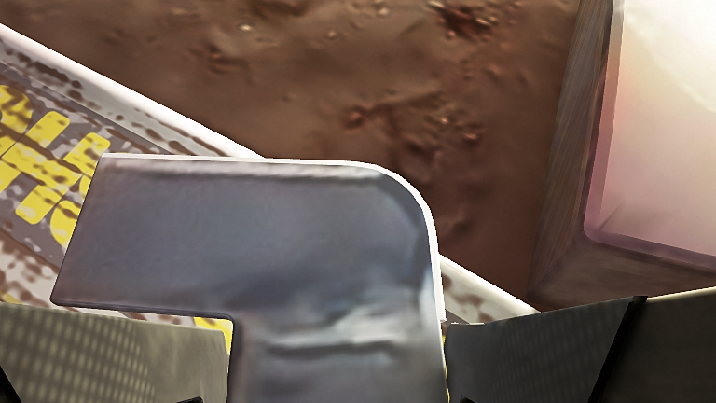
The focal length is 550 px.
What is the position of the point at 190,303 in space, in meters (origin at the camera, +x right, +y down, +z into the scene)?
(-0.030, 0.018, 0.099)

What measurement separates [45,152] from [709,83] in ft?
1.049

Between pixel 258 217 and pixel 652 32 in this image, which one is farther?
pixel 652 32

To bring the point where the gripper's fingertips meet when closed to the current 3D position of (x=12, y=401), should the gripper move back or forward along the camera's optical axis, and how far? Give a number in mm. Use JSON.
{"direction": "back", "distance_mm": 53}

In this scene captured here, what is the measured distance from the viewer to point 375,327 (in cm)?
9.5

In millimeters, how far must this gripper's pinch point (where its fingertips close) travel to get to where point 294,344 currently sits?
8

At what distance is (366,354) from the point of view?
0.306 feet

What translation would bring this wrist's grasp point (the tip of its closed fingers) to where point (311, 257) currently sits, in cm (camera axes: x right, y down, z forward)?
(-0.5, -1.7, 1.1)

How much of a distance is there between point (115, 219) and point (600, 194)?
161 millimetres

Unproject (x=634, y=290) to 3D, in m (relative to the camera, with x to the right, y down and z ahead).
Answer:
(0.109, 0.035, 0.216)

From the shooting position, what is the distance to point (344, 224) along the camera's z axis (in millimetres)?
106

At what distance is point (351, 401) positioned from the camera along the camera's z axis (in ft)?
0.294

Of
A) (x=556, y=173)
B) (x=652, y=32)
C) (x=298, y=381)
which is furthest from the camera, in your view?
(x=556, y=173)

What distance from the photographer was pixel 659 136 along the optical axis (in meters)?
0.207

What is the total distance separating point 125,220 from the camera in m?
0.108

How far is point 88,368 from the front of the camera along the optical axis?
1.83 inches

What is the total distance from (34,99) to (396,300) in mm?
301

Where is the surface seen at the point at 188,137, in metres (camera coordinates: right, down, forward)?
(-0.092, -0.035, 0.299)

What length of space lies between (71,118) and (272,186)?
24.9cm

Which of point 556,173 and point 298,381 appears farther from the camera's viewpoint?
point 556,173

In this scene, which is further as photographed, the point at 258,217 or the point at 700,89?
the point at 700,89

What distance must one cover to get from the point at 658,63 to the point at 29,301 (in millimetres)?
297

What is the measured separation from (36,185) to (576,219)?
0.865 ft

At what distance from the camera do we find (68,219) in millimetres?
278

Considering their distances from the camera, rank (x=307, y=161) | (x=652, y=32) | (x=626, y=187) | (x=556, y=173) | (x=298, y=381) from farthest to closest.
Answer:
1. (x=556, y=173)
2. (x=652, y=32)
3. (x=626, y=187)
4. (x=307, y=161)
5. (x=298, y=381)

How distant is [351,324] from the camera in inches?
3.77

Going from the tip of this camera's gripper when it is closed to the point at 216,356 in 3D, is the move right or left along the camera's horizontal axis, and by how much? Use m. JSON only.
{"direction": "left", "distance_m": 0.018}
